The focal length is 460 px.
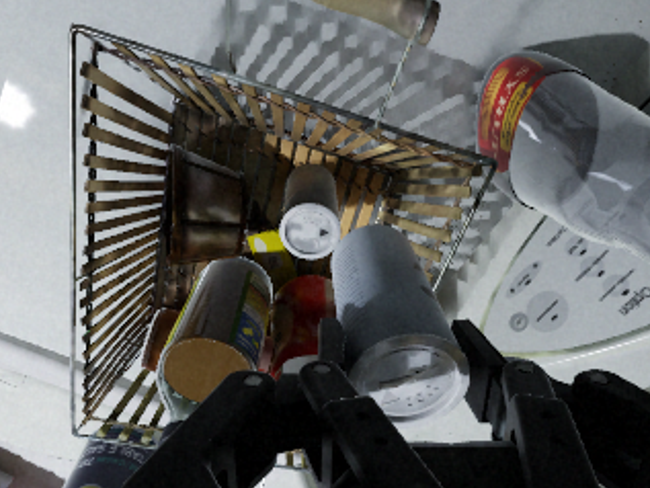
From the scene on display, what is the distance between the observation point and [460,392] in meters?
0.148

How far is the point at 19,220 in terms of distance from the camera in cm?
41.1

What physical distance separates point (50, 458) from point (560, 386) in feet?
2.016

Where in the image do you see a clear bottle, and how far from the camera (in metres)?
[538, 107], 0.280 metres

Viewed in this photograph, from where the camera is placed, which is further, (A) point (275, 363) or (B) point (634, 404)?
(A) point (275, 363)

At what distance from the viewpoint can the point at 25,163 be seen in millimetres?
390

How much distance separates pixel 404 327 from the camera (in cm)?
14.2

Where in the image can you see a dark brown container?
[218,222]

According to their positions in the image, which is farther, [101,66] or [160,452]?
[101,66]

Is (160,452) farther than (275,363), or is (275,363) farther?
(275,363)

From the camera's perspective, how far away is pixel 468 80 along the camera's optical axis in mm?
370

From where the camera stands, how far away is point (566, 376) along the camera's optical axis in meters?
0.358

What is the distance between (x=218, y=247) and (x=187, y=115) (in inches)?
4.32

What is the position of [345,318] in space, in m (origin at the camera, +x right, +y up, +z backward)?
(0.008, -0.029, -0.167)

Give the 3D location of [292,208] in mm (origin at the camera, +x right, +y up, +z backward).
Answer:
(-21, 20, -312)

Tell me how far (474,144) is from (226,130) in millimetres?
202

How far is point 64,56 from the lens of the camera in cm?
35.9

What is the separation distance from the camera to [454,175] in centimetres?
32.5

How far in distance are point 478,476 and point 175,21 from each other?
358mm
